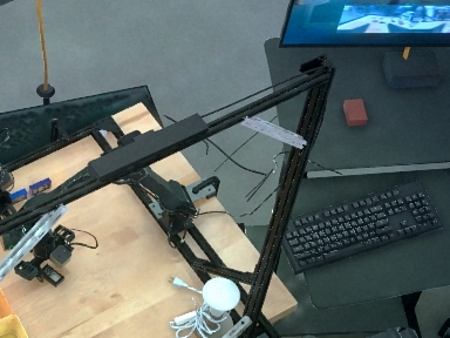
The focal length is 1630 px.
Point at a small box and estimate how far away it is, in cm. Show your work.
Position in the image: (358, 107)
Endpoints: (352, 99), (358, 125)
Size in pixels = sqrt((358 - 352)**2 + (125 - 99)**2) = 27 px
True size ~ 7.5 cm
Distance = focal length * true size / size in pixels = 1630 * 7.5 / 27 = 452.8 cm
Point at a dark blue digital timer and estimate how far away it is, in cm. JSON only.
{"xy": [36, 187], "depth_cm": 430.8}
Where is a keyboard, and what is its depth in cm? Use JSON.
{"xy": [306, 248], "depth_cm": 424.7}
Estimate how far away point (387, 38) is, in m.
4.38
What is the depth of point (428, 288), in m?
4.25
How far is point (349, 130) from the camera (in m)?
4.40
